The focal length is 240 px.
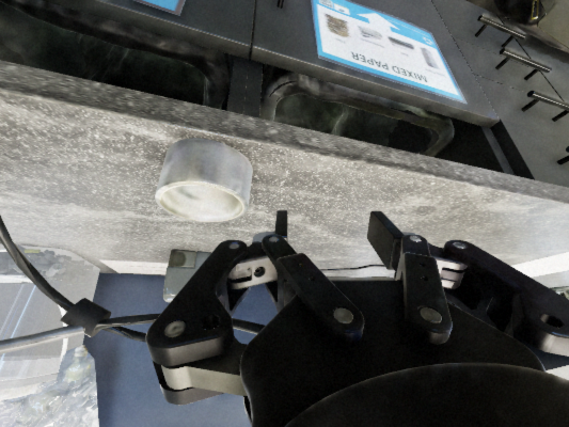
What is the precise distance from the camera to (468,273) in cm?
11.8

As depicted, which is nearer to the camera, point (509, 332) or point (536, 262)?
point (509, 332)

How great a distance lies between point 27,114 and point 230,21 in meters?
0.265

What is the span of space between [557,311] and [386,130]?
2.146 feet

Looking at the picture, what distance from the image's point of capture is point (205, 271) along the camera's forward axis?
0.096 m

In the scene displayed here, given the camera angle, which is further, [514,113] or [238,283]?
[514,113]

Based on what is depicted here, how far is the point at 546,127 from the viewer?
1.621 feet

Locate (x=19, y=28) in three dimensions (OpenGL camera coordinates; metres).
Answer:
(-0.405, 0.284, -0.380)

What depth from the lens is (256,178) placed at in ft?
0.963

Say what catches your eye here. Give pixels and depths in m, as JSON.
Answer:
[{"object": "grey ring", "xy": [201, 165], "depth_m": 0.219}, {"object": "drawer", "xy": [555, 123], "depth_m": 0.519}]

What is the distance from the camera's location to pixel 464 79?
0.476 meters

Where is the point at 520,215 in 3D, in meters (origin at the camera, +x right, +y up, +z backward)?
(0.376, -0.002, -0.383)

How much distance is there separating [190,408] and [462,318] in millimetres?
767

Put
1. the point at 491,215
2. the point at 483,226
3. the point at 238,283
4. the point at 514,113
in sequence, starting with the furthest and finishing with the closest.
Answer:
1. the point at 514,113
2. the point at 483,226
3. the point at 491,215
4. the point at 238,283

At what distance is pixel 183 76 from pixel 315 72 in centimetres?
61.8

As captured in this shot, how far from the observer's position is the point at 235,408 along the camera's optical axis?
0.643m

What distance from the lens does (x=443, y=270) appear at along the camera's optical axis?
117mm

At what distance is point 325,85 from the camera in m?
0.404
